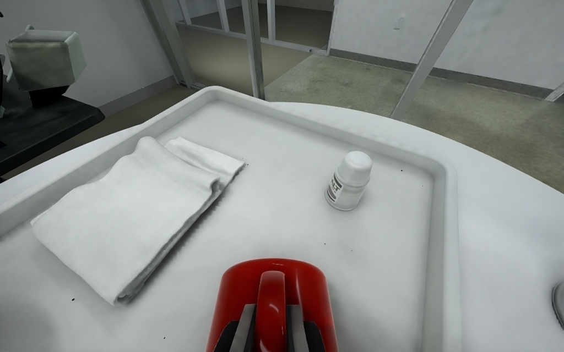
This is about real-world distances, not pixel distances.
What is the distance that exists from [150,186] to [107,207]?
0.044 metres

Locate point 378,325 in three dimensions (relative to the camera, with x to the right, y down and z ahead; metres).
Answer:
(0.084, 0.130, 0.154)

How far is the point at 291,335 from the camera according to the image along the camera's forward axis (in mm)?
63

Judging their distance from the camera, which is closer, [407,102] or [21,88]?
[21,88]

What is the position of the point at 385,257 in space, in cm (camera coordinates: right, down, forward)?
(11.0, 8.7, 18.8)

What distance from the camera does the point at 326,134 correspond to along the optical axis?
30.3cm

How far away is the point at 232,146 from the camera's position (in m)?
0.296

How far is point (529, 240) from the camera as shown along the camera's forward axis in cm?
20.5

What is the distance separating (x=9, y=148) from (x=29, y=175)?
0.082 meters

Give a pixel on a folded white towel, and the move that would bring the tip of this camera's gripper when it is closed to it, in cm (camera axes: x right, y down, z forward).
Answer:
(120, 236), offset (-15.9, -0.9, 9.6)

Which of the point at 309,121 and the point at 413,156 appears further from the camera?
the point at 309,121

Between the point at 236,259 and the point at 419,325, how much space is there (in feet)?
0.573

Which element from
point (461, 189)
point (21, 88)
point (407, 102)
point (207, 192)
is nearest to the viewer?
point (207, 192)

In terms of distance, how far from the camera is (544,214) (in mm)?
225

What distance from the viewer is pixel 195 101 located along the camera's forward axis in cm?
34.8

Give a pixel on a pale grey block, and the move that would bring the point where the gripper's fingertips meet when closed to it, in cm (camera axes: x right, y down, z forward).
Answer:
(37,55), offset (-47.1, -30.6, 26.2)

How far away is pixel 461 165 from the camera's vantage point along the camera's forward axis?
0.276m

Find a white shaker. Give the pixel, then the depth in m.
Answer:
(337, 192), 0.206 m

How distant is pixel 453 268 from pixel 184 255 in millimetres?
259

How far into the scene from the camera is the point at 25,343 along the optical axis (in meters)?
0.147
